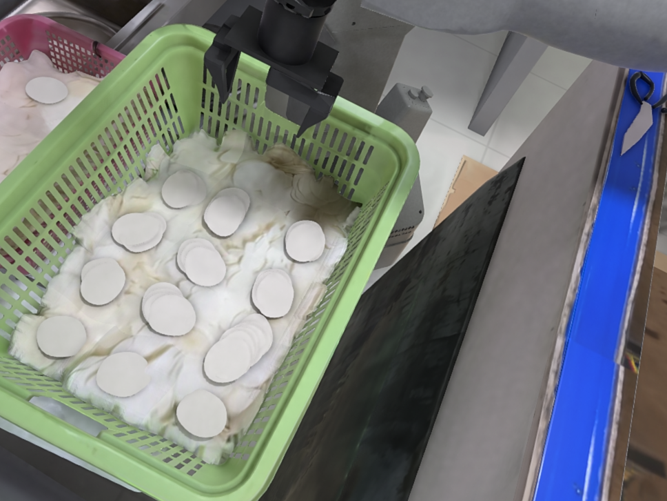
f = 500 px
1. Which one is closer to the lens, the pink plastic basket @ (31, 32) or the green plastic basket @ (102, 105), in this image?
The green plastic basket
2. Compute the depth of the point at (140, 296) in camera coordinates.
~27.1 inches
3. Depth estimate for the point at (213, 218), please.
~29.1 inches
4. Compare the point at (283, 30) with the point at (45, 321): which one is closer to the camera?
The point at (283, 30)
5. how far away is the point at (96, 101) from the camera in this shot
~25.4 inches
6. I'd like to know the distance between the pink plastic basket @ (31, 32) and the green plastic basket @ (102, 105).
~12.2 inches
